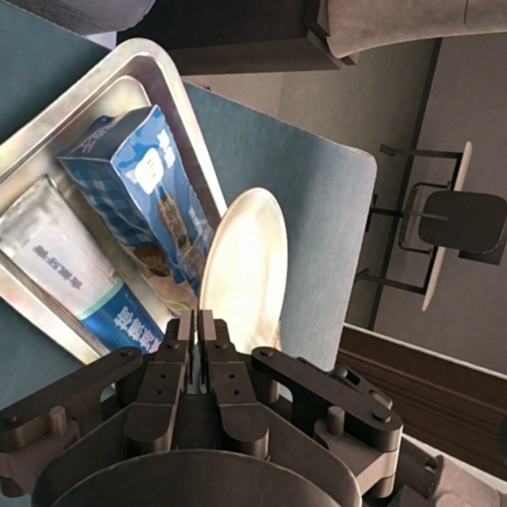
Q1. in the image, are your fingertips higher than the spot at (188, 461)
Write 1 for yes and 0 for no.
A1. 1

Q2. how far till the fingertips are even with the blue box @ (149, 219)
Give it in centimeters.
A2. 3.9 centimetres

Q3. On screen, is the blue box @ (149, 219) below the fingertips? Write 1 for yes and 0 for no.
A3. 0

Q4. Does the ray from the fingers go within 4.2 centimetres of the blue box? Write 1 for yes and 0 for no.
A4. 0

